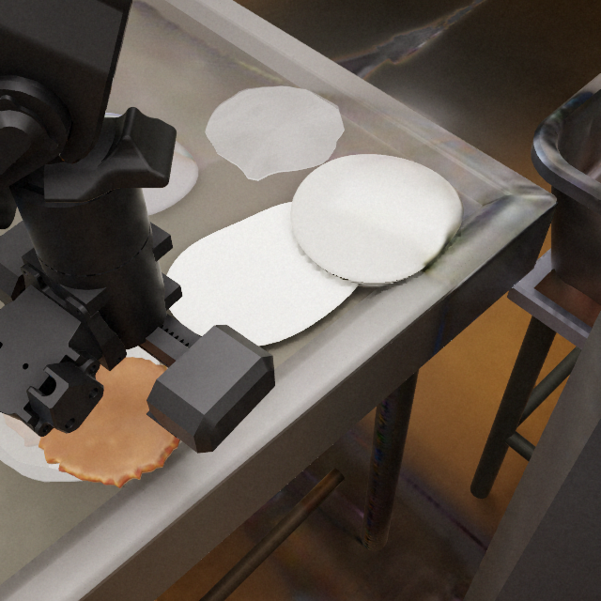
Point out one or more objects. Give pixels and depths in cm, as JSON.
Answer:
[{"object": "translucent disc", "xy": [269, 115], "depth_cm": 77.0}]

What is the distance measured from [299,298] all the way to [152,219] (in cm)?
16.4

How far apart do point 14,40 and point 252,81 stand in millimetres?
560

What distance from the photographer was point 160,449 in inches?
18.79

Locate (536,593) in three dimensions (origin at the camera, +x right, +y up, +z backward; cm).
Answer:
(20.2, -25.1, -66.8)

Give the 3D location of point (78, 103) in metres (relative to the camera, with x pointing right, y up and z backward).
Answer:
(-0.081, 0.072, -0.286)

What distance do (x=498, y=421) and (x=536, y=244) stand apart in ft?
1.766

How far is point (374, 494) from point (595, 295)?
49.8cm

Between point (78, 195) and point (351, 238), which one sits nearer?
point (78, 195)

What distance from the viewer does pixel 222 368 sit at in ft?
1.320

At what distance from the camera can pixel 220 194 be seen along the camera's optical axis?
2.315 feet

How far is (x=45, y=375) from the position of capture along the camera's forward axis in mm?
377

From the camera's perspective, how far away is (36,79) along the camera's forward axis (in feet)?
0.911

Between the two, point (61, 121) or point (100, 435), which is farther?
point (100, 435)

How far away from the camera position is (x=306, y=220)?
2.140 feet

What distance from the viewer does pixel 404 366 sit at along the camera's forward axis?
65.8 cm

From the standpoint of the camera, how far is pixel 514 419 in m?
1.166

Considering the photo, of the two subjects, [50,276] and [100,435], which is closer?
[50,276]
